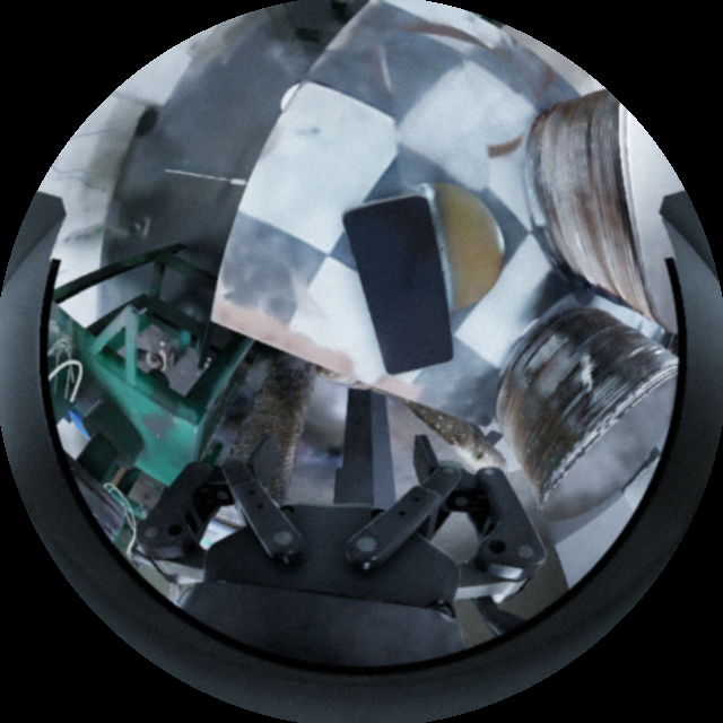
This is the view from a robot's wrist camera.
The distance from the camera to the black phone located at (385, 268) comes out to 0.204 m.
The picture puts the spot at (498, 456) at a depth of 0.611 m.
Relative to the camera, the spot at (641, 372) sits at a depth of 0.113 m.
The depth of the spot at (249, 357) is 1.144 m.
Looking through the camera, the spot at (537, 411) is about 0.204 m away.
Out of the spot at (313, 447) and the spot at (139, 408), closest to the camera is the spot at (139, 408).
